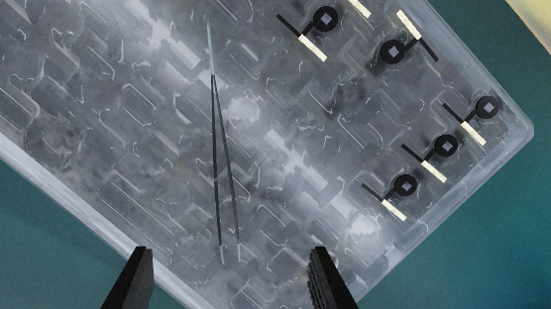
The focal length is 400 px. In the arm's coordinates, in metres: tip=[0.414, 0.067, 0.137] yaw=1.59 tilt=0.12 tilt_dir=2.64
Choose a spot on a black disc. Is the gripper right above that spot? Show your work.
Black disc: at (407, 184)
Where the gripper would land: (226, 218)
Gap right in the picture ~ 0.109 m
Gap up in the picture ~ 0.020 m
Picture right, in the arm's axes = (cos(yaw), sin(yaw)) = (cos(1.59), sin(1.59)) = (-0.019, 1.000)
Picture up, in the arm's axes = (-sin(yaw), cos(yaw)) = (-1.000, -0.019)
Move = gap right * picture right + gap up * picture up = 0.109 * (-0.019, 1.000) + 0.020 * (-1.000, -0.019) = (-0.022, 0.109) m
New position = tip + move = (0.414, 0.067) + (-0.022, 0.109) = (0.392, 0.176) m
Distance to move = sqrt((-0.022)**2 + 0.109**2) = 0.111 m
Lined up (within 0.02 m)? 0.111 >= 0.02, so no
